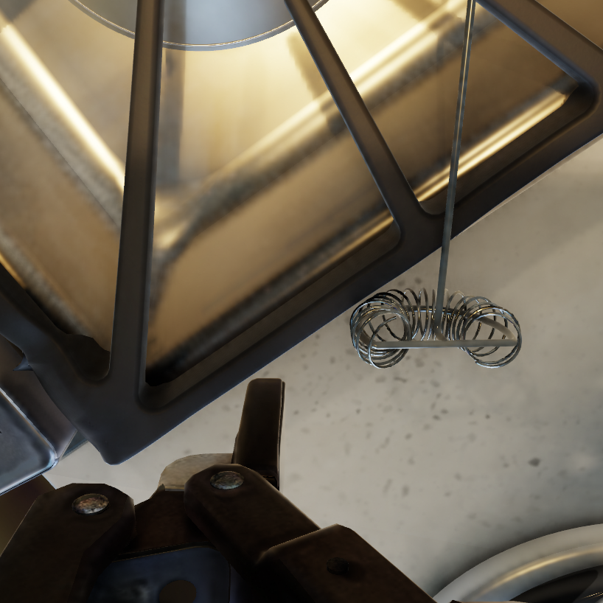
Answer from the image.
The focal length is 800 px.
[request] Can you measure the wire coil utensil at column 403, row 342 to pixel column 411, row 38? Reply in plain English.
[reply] Straight-line distance, the wire coil utensil at column 403, row 342 to pixel column 411, row 38: 12.4 centimetres.
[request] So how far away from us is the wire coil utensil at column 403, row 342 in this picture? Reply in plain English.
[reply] The estimated depth of the wire coil utensil at column 403, row 342 from the camera is 23.6 centimetres.
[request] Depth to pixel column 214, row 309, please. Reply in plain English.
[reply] From the viewpoint of this photo, pixel column 214, row 309 is 28.4 centimetres away.
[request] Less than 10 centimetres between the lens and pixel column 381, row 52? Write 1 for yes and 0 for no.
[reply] 0
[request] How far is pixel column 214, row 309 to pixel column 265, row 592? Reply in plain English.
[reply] distance from pixel column 214, row 309 to pixel column 265, row 592 is roughly 19.4 centimetres
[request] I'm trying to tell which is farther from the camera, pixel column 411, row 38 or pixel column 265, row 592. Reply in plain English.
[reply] Between pixel column 411, row 38 and pixel column 265, row 592, the one lying at greater depth is pixel column 411, row 38.
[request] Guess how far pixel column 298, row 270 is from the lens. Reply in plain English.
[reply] Pixel column 298, row 270 appears at a camera distance of 27.5 centimetres.
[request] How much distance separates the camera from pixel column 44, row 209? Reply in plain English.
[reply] From where the picture was taken, pixel column 44, row 209 is about 29.0 centimetres away.
